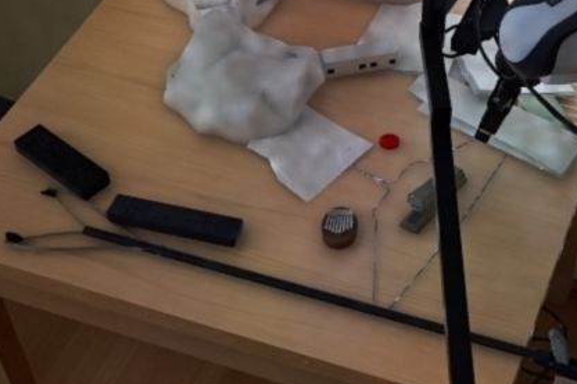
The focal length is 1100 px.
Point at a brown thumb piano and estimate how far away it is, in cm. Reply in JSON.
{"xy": [340, 219], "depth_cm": 159.1}
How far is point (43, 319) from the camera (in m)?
2.449
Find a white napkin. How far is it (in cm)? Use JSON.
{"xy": [314, 164], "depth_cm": 168.9}
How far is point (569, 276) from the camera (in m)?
2.422
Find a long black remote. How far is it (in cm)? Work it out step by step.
Position in the image: (132, 216)
Edge pixels: (109, 206), (241, 234)
Span in pixels = sqrt((241 - 109)**2 + (234 - 206)**2) = 135 px
Physical span ~ 19.7 cm
Depth = focal length * physical span / span in pixels = 1100 * 19.7 / 135 = 160.5 cm
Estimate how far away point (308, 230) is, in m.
1.609
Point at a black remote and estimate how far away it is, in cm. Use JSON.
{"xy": [65, 169], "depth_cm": 163.6}
